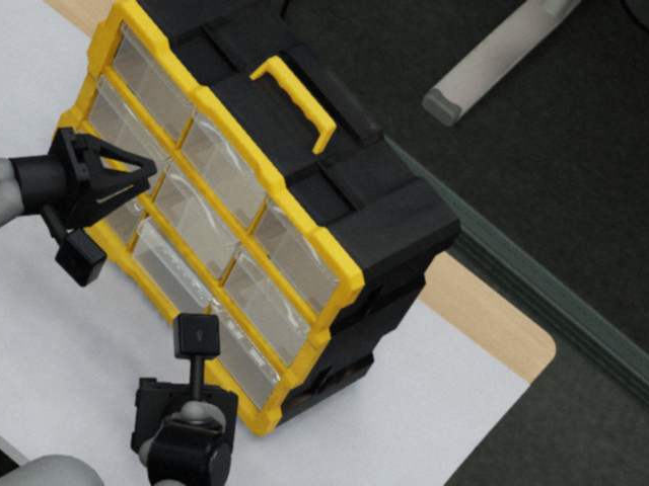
the spot at pixel column 361, row 119 distance from viewpoint: 2.37 m
3D distance between the spot at pixel column 244, row 157 and the spot at pixel column 560, row 56: 1.71 m
range the spot at pixel column 173, row 385 to the spot at pixel column 117, row 468: 0.15 m
spatial distance the spot at pixel column 361, row 119 to the spot at pixel column 571, row 369: 1.26 m
lens-to-spot at pixel column 173, row 385 distance: 2.30 m
